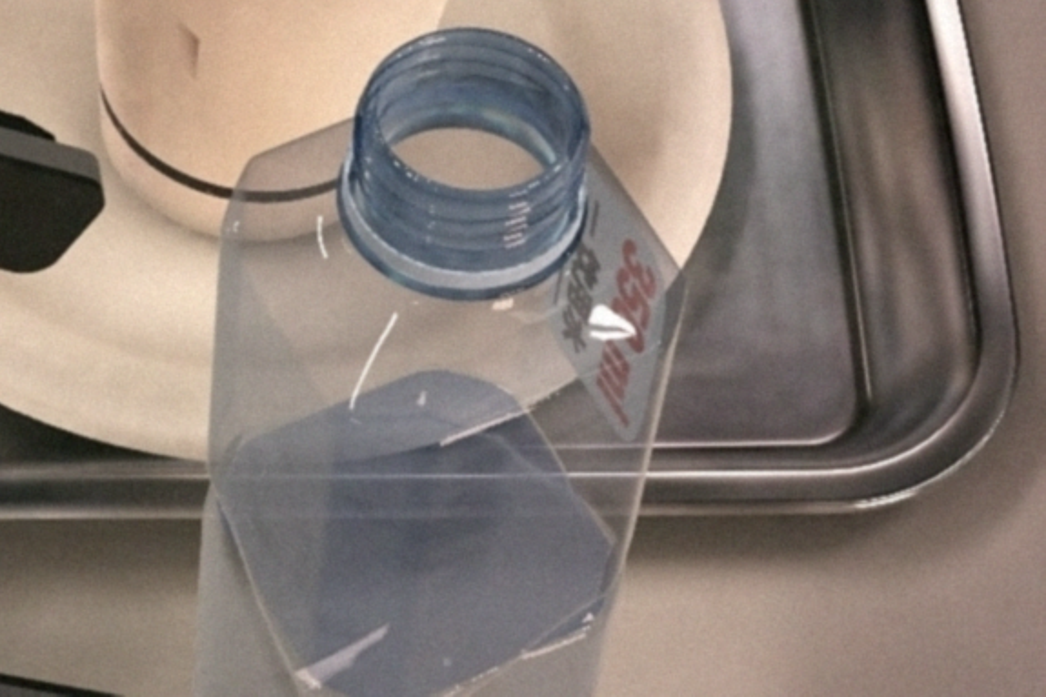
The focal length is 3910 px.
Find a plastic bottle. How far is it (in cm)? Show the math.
Position in the image: (475, 510)
Edge pixels: (213, 354), (667, 382)
Apparent size = √((667 − 213)² + (382 − 354)²) = 455 px
Physical size ≈ 6.4 cm
Depth = focal length × physical size / apparent size = 3910 × 6.4 / 455 = 55.0 cm
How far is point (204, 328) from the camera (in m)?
0.684
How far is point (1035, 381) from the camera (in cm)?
69.7
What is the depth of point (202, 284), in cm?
68.9
